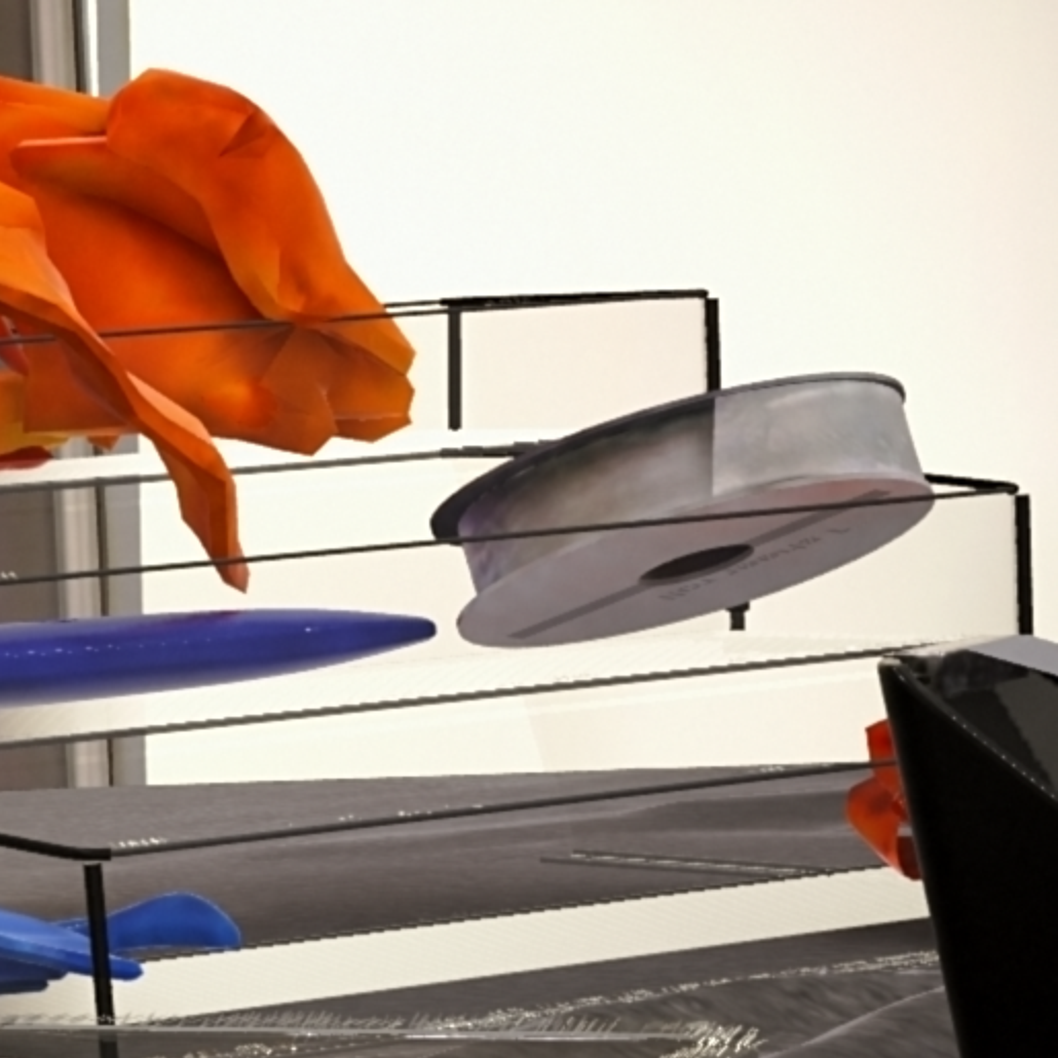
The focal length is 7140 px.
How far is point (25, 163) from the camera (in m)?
1.20
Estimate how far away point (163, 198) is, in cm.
119.9
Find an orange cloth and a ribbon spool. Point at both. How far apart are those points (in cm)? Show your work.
Orange cloth: pixel (64, 251), depth ~ 120.1 cm
Ribbon spool: pixel (693, 455), depth ~ 115.4 cm
Difference across the image ~ 10.6 cm
Depth difference = 120.1 - 115.4 = 4.7 cm
Total distance = sqrt(difference across the image**2 + depth difference**2) = sqrt(10.6**2 + 4.7**2) = 11.6 cm
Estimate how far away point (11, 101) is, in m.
1.21
